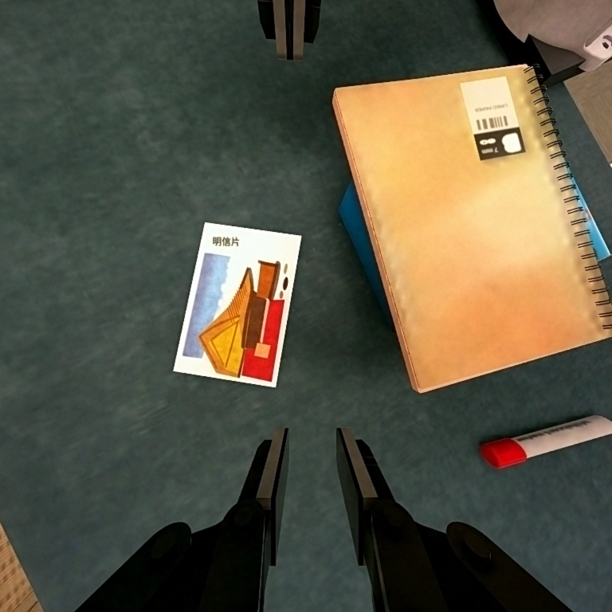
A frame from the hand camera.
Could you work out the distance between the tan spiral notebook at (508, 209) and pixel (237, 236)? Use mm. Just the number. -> 214
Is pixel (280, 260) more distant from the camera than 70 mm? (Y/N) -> Y
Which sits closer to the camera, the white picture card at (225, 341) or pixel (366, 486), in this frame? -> pixel (366, 486)
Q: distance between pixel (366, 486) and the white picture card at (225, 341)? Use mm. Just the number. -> 145
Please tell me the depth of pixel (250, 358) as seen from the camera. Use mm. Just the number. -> 166
